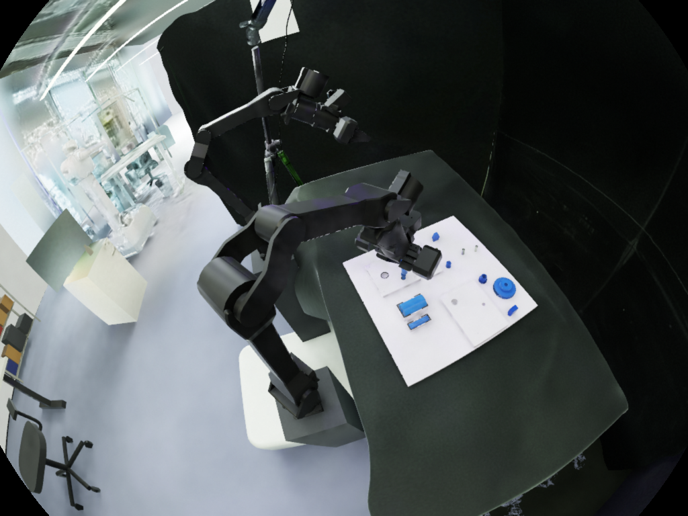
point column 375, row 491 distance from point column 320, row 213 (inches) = 20.3
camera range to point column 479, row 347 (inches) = 20.9
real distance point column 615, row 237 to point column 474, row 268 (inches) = 26.4
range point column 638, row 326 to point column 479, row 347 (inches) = 32.1
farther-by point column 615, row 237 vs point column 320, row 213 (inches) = 13.3
